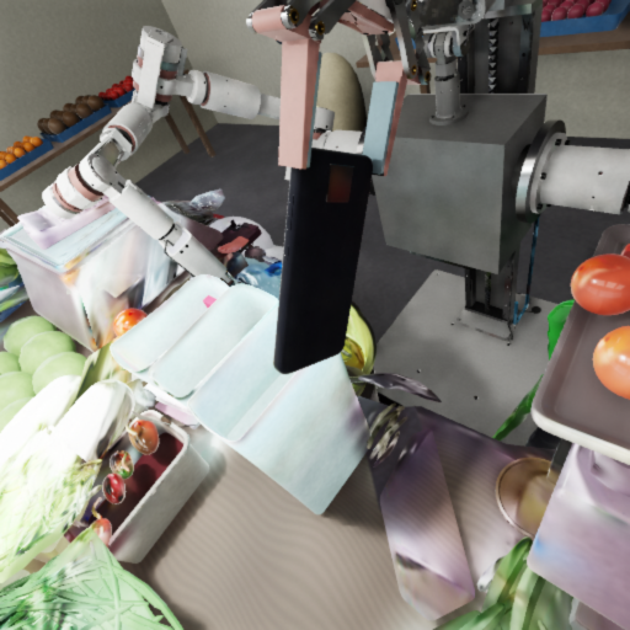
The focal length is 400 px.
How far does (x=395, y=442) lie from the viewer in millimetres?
556

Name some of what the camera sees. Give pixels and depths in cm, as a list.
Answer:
- napa cabbage (103, 411): 60.0 cm
- translucent tub (190, 370): 49.2 cm
- black smartphone (315, 336): 31.0 cm
- small tub (158, 503): 55.6 cm
- pale blue tray (75, 251): 66.3 cm

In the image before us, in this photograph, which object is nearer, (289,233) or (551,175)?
(289,233)

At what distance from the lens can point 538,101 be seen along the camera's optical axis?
2.187 ft

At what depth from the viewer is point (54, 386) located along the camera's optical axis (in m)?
0.644

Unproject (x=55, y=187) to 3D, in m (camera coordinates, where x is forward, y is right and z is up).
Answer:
(0.517, -0.333, 0.164)

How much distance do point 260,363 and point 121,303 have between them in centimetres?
38.9

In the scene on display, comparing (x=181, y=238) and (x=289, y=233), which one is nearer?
(x=289, y=233)

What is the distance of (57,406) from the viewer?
63.1 centimetres

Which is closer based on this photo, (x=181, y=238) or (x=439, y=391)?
(x=181, y=238)

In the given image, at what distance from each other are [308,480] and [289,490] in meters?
0.027

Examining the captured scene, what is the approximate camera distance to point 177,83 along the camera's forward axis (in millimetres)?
749

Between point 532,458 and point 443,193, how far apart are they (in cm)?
47.5

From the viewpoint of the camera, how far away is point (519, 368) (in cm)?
119.0

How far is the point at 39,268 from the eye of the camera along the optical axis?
69.4 cm

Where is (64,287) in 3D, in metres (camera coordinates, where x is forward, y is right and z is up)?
(0.663, -0.412, 0.046)

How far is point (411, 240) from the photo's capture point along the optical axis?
2.937 feet

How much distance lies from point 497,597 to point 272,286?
603 millimetres
